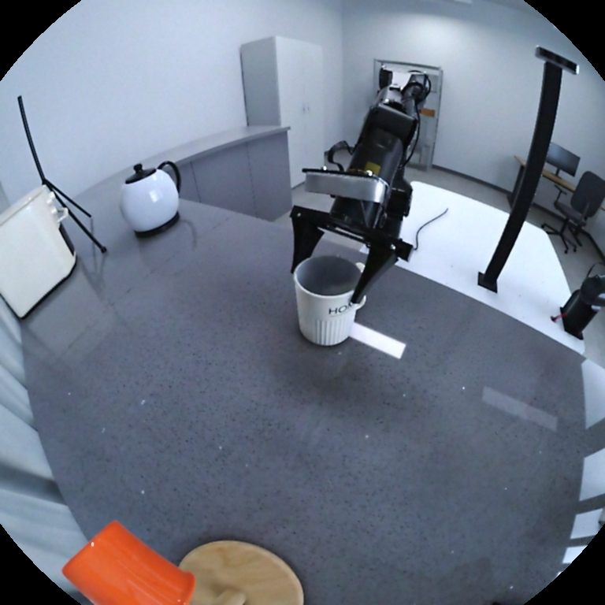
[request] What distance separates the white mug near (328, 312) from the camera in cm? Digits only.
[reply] 29.4
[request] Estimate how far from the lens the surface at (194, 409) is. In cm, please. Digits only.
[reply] 28.6
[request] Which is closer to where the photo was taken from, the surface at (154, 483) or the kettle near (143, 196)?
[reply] surface at (154, 483)
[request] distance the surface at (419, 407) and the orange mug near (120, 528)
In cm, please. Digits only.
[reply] 32.0
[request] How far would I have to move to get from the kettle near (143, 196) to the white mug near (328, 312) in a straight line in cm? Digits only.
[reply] 54.4
